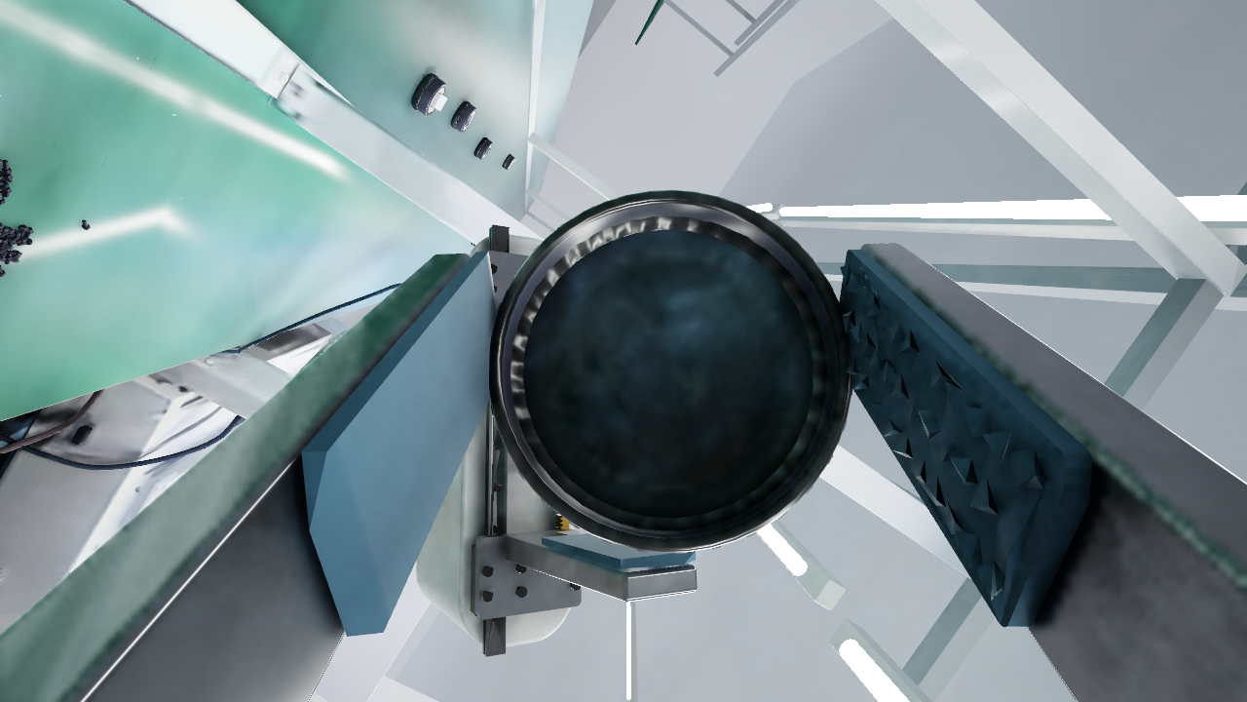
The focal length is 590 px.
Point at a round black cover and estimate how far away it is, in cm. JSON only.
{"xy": [620, 344], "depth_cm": 10.1}
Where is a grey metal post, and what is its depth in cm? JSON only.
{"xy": [290, 90], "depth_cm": 48.6}
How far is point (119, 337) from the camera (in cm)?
49.6
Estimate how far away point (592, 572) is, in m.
0.145
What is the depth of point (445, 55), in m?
0.840
